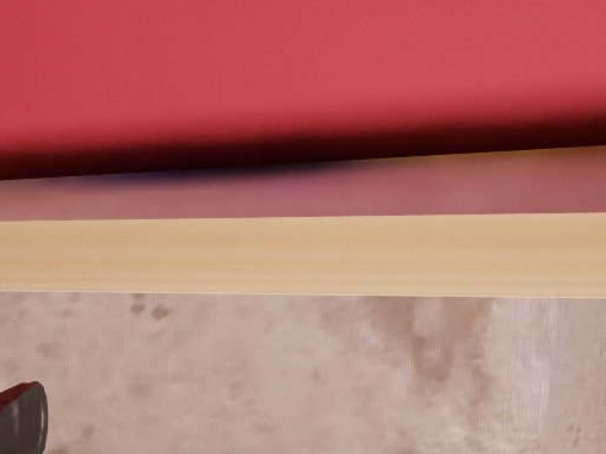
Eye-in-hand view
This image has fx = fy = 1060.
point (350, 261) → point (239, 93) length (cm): 7.3
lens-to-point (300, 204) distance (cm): 36.6
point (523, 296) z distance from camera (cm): 34.5
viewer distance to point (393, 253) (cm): 35.4
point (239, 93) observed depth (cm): 37.8
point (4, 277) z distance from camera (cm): 42.1
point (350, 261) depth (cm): 36.1
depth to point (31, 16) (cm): 38.4
